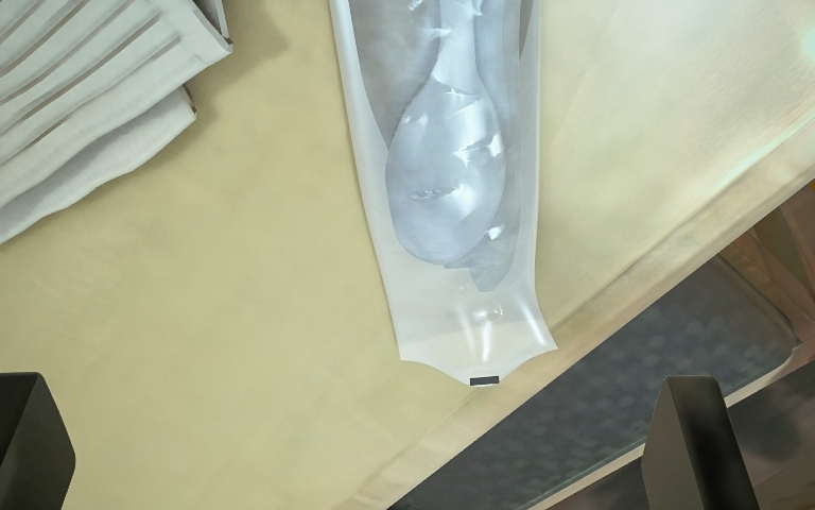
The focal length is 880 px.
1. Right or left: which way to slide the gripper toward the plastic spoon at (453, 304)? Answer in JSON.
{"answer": "right"}
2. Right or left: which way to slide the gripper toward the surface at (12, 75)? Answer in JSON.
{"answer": "left"}
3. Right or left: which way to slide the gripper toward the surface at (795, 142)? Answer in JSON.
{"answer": "right"}
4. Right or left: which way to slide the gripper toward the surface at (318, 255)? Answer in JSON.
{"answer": "left"}
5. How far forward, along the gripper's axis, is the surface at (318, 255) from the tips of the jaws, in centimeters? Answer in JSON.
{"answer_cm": 11.0}
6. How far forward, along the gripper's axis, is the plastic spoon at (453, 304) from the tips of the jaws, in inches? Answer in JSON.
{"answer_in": 3.6}
